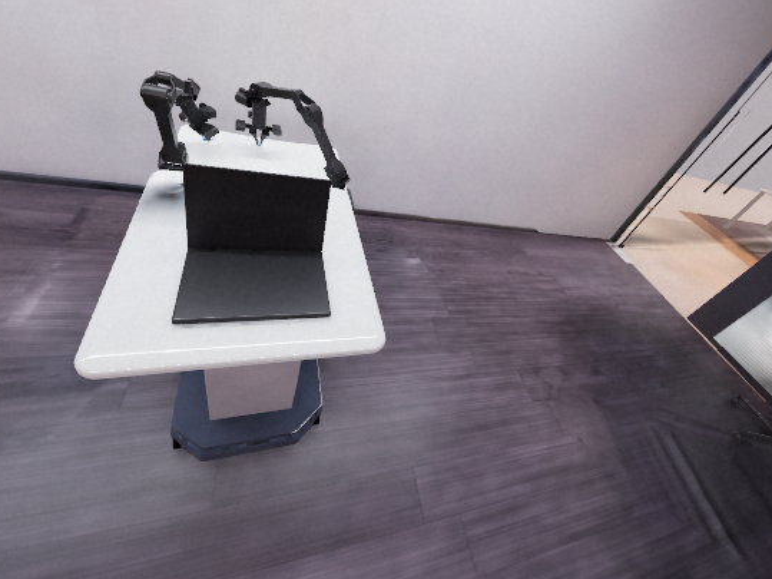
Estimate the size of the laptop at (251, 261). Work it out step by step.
True size ~ 40.9 cm
Opposite edges: (251, 320), (252, 170)
Size in the image = sqrt((252 - 251)**2 + (320 - 170)**2) = 150 px
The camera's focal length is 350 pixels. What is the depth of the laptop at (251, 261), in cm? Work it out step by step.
Depth = focal length * true size / size in the image = 350 * 40.9 / 150 = 95.4 cm
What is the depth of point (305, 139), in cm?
217.7
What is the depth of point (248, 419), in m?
1.30
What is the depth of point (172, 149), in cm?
125.4
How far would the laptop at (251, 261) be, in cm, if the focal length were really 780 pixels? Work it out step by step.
Depth = focal length * true size / size in the image = 780 * 40.9 / 150 = 212.7 cm
